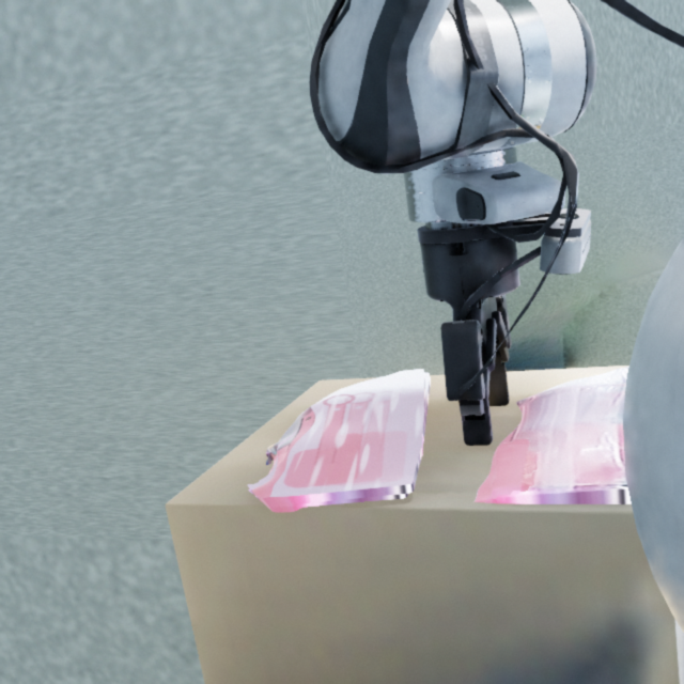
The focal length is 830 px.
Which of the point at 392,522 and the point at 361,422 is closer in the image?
the point at 392,522

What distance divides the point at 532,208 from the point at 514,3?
0.14 metres

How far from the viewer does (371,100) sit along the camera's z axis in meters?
0.48

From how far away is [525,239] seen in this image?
0.56 m

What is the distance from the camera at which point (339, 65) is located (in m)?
0.49

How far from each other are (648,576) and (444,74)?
32.9 centimetres

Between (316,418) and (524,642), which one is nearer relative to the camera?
(524,642)

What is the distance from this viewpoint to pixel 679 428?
0.357 feet

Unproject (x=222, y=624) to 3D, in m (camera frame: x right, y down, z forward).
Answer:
(-0.093, 0.220, 0.645)

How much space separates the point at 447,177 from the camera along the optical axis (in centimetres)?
60.2

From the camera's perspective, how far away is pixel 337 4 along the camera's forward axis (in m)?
0.50

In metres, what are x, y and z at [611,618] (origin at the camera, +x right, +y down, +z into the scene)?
(0.172, 0.176, 0.528)

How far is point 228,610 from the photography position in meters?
0.64

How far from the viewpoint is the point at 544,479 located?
553mm

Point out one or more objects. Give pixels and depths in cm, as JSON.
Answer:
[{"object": "bagged spatulas", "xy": [389, 420], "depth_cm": 70.0}]

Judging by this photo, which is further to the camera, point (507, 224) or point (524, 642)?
point (507, 224)

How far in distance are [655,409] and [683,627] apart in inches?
1.34

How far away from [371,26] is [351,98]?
0.145 feet
